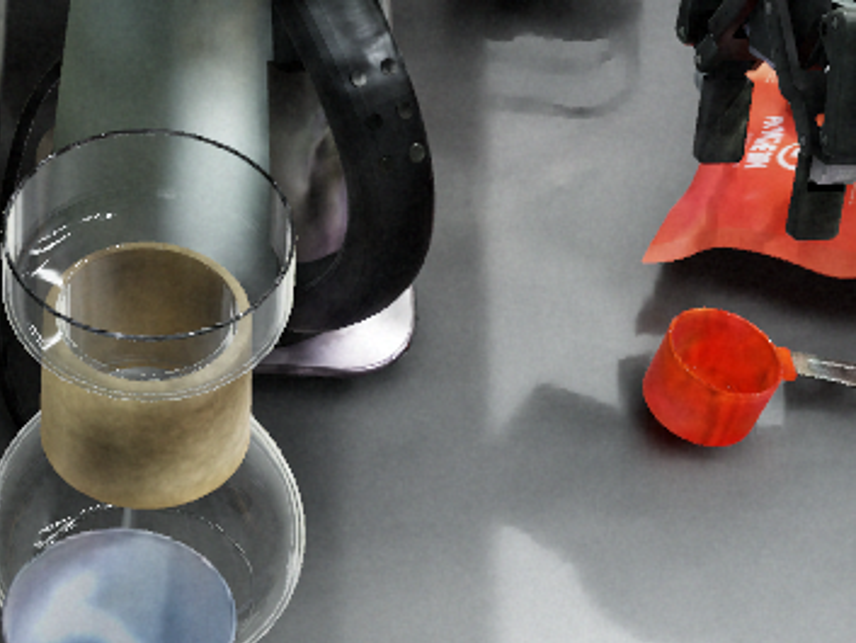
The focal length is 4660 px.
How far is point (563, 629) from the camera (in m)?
1.92
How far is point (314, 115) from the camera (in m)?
1.90
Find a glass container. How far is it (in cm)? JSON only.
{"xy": [170, 311], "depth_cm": 185.4}
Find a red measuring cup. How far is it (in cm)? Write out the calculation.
Location: (718, 377)
Edges: (724, 446), (767, 337)
Size in pixels = sqrt((767 - 724)**2 + (446 - 337)**2) = 117 px
Physical size ~ 5.2 cm
Distance from the camera = focal length * physical size / size in pixels = 4660 * 5.2 / 117 = 207.1 cm
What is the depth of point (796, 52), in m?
1.88
